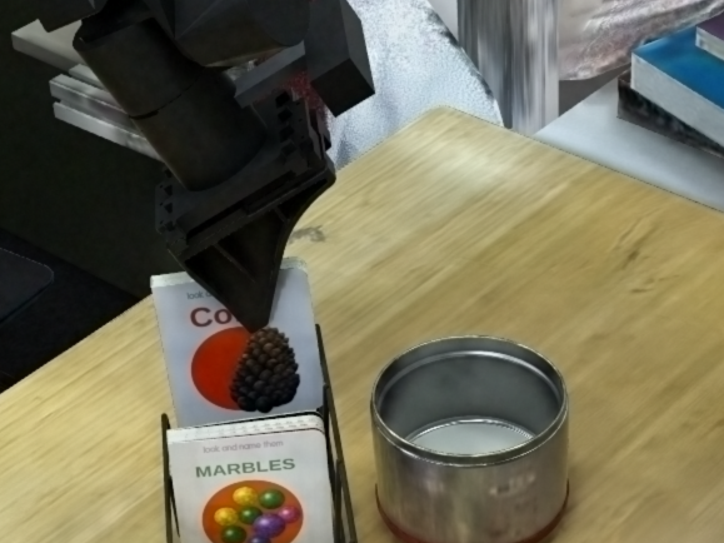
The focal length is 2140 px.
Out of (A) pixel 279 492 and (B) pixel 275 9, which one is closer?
(B) pixel 275 9

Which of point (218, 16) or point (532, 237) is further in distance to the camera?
point (532, 237)

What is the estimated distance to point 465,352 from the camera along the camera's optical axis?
4.266ft

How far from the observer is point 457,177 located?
1.60 meters

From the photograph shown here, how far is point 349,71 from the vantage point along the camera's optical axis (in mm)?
1107

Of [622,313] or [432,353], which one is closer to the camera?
[432,353]

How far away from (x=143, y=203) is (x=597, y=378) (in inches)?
53.10

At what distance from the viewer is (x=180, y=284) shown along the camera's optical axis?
1211mm

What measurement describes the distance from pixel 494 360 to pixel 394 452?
0.11 metres

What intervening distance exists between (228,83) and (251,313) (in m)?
0.14

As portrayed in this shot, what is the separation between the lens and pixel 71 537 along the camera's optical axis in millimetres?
1295

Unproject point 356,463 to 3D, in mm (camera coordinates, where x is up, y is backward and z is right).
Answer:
(-120, -1337, -3)

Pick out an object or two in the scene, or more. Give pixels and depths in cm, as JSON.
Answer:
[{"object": "silver metal container", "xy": [443, 497], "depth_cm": 122.4}, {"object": "white book", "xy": [265, 513], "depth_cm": 123.5}]

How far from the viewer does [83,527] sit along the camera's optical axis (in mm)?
1301

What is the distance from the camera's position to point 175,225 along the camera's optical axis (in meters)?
1.15

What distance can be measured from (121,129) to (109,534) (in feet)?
3.02

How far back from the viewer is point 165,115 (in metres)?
1.13

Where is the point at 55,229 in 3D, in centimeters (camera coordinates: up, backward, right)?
(5.6, -283.6, -40.7)
